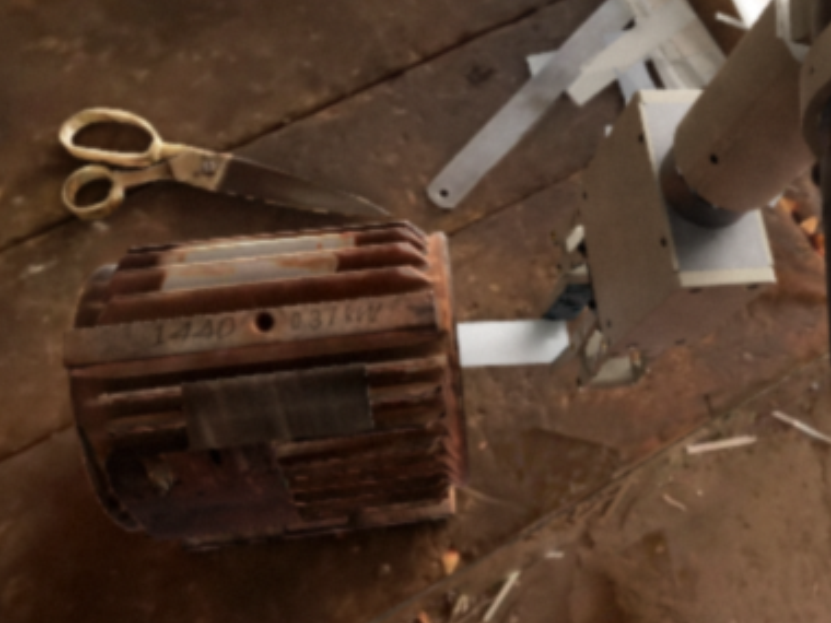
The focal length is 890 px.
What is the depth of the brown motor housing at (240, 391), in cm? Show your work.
True span: about 17.4 cm
Edge pixels: (72, 408), (460, 369)
Span in the image = sqrt((460 - 72)^2 + (408 - 369)^2) = 390 px
Distance from the camera = focal length * true span / span in the image = 890 * 17.4 / 390 = 39.7 cm
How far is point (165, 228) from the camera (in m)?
0.585
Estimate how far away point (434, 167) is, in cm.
61.2
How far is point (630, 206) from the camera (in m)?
0.350
